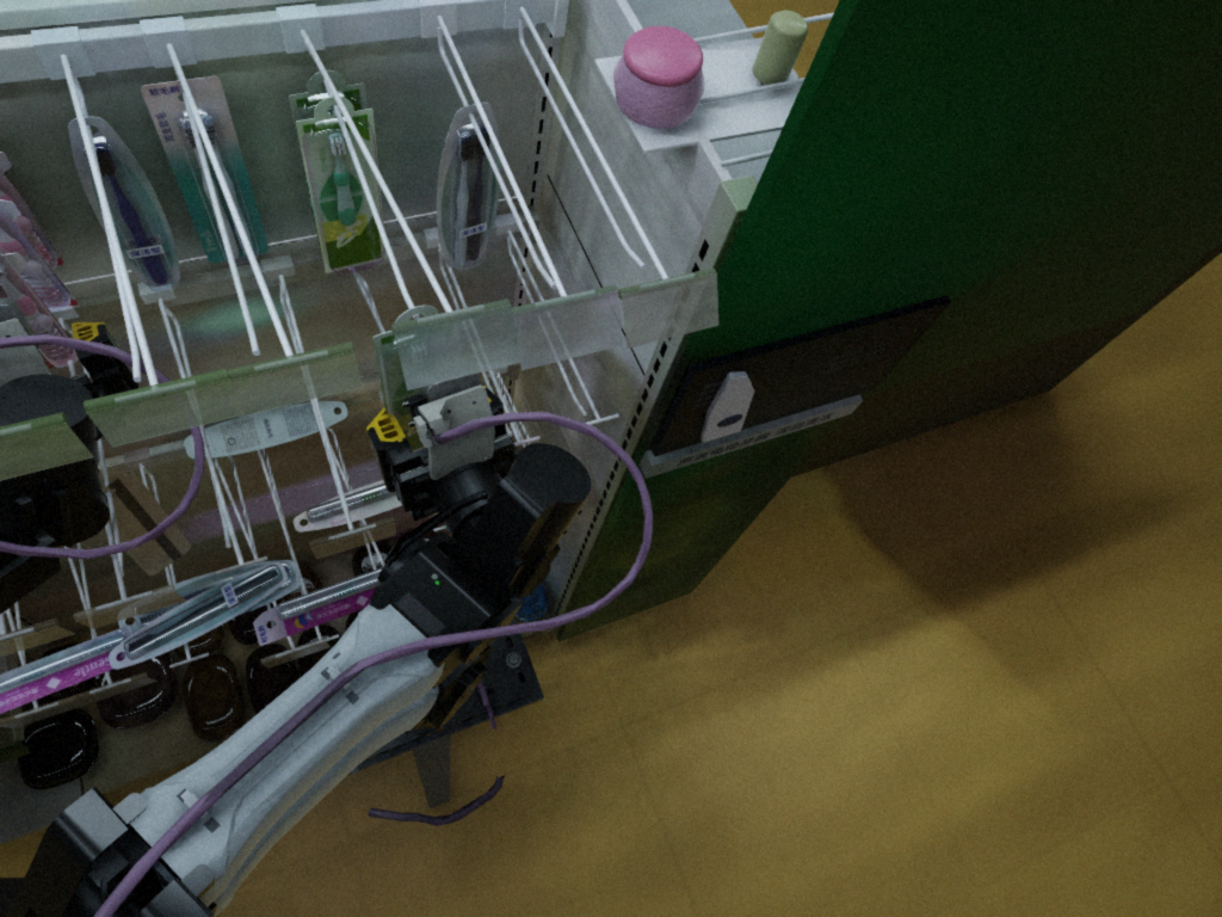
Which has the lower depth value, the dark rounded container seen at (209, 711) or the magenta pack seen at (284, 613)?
the magenta pack
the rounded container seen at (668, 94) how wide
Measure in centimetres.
~7.3cm
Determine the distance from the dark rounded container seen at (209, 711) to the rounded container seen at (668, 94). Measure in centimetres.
~141.5cm
